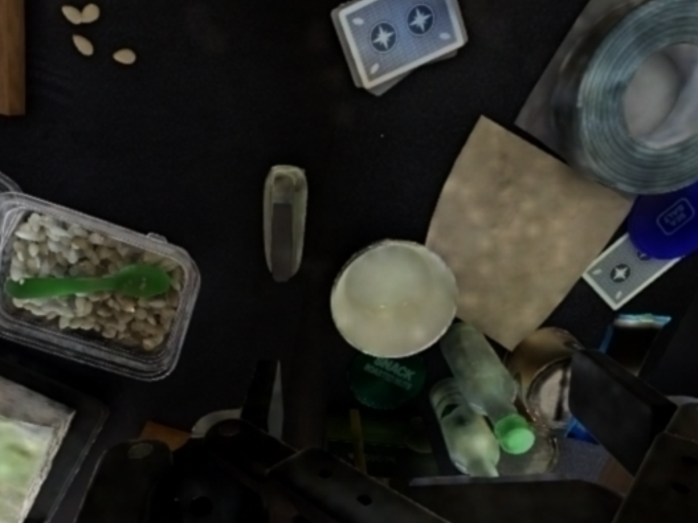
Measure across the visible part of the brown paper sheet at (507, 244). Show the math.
Actual size ≈ 17.9 cm
Edges: (464, 321), (557, 160)
Apparent size = √((557 - 464)² + (321 - 160)²) = 186 px
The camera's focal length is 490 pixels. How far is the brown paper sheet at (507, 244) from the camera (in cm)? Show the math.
Depth = focal length · actual size / apparent size = 490 · 17.9 / 186 = 47.2 cm
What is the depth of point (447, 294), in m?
0.449
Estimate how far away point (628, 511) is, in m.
0.074
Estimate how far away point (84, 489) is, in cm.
60.9
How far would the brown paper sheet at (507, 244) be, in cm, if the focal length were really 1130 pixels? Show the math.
Depth = focal length · actual size / apparent size = 1130 · 17.9 / 186 = 108.7 cm
